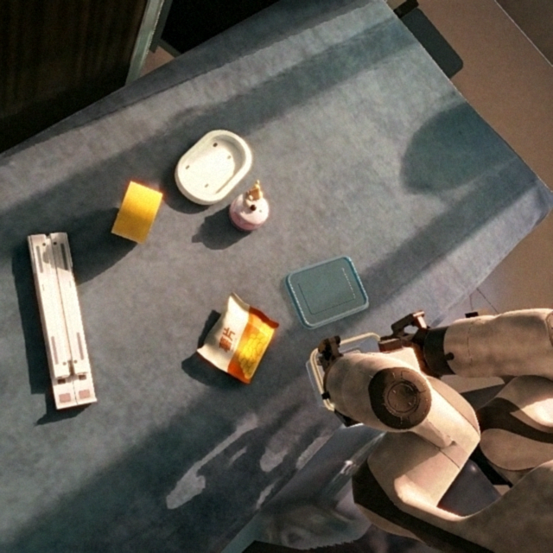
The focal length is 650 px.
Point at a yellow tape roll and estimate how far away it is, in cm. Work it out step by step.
Position in the image: (137, 200)
Opposite edges: (127, 238), (147, 187)
Apparent size = √((147 − 127)² + (238 − 187)²) = 55 px
Real size ≈ 8.8 cm
Depth = focal length × real size ÷ apparent size = 650 × 8.8 ÷ 55 = 104.0 cm
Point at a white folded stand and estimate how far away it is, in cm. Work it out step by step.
Position in the image: (68, 358)
Opposite edges: (46, 235), (76, 405)
Apparent size = √((76 − 46)² + (405 − 235)²) = 173 px
Real size ≈ 26.9 cm
Depth = focal length × real size ÷ apparent size = 650 × 26.9 ÷ 173 = 101.1 cm
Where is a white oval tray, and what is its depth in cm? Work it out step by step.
Position in the image: (210, 157)
Opposite edges: (192, 146), (233, 187)
Apparent size = √((233 − 192)² + (187 − 146)²) = 58 px
Real size ≈ 10.2 cm
Depth = focal length × real size ÷ apparent size = 650 × 10.2 ÷ 58 = 114.3 cm
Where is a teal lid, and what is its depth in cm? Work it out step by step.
Position in the image: (325, 295)
Opposite edges: (315, 263), (337, 319)
Apparent size = √((337 − 315)² + (319 − 263)²) = 60 px
Real size ≈ 11.0 cm
Depth = focal length × real size ÷ apparent size = 650 × 11.0 ÷ 60 = 119.2 cm
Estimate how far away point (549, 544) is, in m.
0.564
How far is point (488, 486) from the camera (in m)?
1.175
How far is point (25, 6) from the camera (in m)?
1.019
